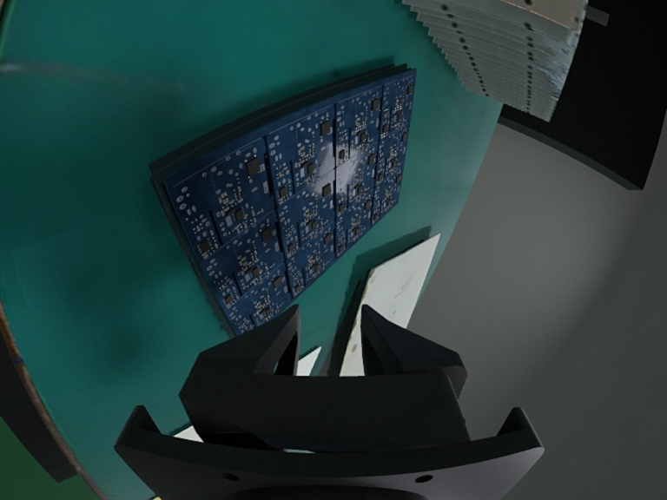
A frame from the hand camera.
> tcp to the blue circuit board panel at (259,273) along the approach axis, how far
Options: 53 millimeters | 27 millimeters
27 millimeters
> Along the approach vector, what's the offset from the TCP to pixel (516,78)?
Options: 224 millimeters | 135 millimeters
135 millimeters
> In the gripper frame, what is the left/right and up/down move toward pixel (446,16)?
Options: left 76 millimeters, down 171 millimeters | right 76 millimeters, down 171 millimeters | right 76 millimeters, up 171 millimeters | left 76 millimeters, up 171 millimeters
right 76 millimeters, up 171 millimeters
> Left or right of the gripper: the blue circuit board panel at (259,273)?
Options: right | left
left
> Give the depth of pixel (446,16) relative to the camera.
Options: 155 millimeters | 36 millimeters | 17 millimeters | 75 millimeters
155 millimeters
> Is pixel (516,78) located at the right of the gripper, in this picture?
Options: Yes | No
Yes
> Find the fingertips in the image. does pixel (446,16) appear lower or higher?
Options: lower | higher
higher
